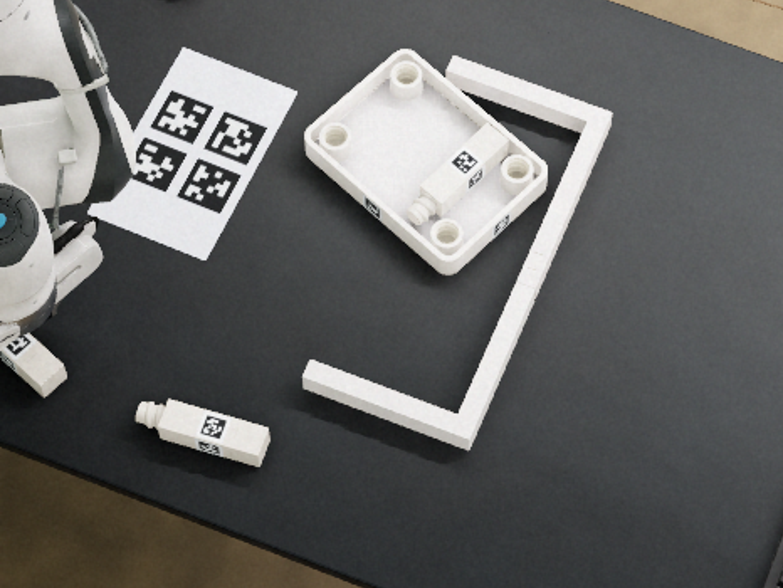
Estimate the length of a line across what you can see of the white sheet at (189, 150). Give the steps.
Actual size ≈ 13.0 cm
Opposite edges: (139, 123), (248, 182)
Apparent size = √((248 − 139)² + (182 − 123)²) = 124 px
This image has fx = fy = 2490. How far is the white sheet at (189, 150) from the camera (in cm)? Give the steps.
Distance from the camera = focal length × actual size / apparent size = 2490 × 13.0 / 124 = 261.0 cm
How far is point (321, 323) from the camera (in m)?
2.430
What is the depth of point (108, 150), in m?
2.175
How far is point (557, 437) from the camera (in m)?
2.392
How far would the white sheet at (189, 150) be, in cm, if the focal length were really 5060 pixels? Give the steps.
Distance from the camera = focal length × actual size / apparent size = 5060 × 13.0 / 124 = 530.5 cm
